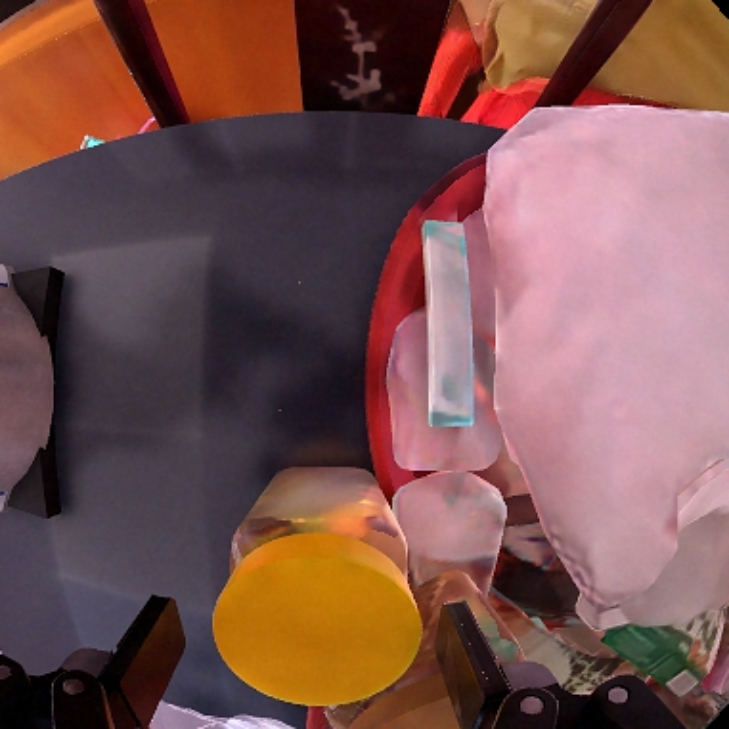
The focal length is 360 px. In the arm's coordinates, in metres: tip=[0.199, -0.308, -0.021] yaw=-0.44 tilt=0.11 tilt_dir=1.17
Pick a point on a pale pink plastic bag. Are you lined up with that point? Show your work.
Pale pink plastic bag: pixel (605, 305)
Going straight down, the gripper lands at: (314, 558)
Gap right in the image ≈ 0.103 m
Gap up in the image ≈ 0.098 m
Image right, in the arm's axes = (cos(yaw), sin(yaw)) = (cos(-0.44), sin(-0.44)) = (0.905, -0.426)
Image up, in the arm's axes = (-sin(yaw), cos(yaw)) = (0.426, 0.905)
Move = gap right · image right + gap up · image up = 0.103 · (0.905, -0.426) + 0.098 · (0.426, 0.905) = (0.135, 0.045) m
Goal = tip + move = (0.199, -0.308) + (0.135, 0.045) = (0.334, -0.263) m
Length of the move = √(0.135² + 0.045²) = 0.142 m
Lined up (within 0.02 m)? 0.142 ≥ 0.02, so no
